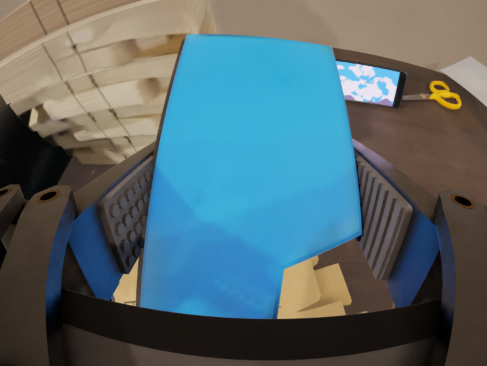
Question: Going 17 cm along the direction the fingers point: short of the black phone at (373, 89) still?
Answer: Yes

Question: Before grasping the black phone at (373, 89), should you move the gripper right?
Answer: Yes

